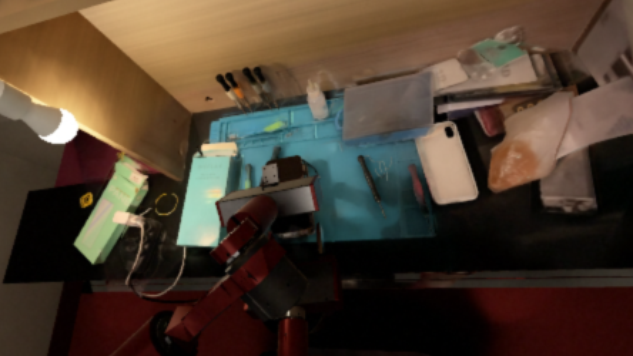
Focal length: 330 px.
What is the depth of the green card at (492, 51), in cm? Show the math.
True size: about 5.7 cm
Opposite edges: (486, 40), (500, 66)
Apparent size = sqrt((500 - 486)^2 + (66 - 40)^2) = 30 px
Depth = focal length * true size / apparent size = 330 * 5.7 / 30 = 62.7 cm
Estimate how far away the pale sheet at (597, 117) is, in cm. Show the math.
True size: about 8.4 cm
Opposite edges: (589, 91), (604, 139)
Apparent size = sqrt((604 - 589)^2 + (139 - 91)^2) = 50 px
Depth = focal length * true size / apparent size = 330 * 8.4 / 50 = 55.4 cm
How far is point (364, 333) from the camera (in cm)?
126.4
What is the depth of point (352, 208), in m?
0.66
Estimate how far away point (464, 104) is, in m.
0.66
